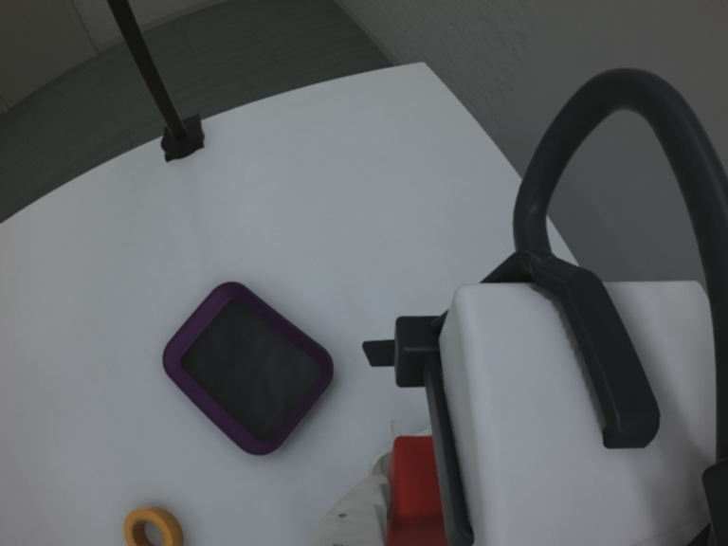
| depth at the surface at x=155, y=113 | 57.0 inches |
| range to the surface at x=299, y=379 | 9.2 inches |
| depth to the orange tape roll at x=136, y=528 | 7.0 inches |
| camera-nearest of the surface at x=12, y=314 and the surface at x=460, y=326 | the surface at x=460, y=326 |
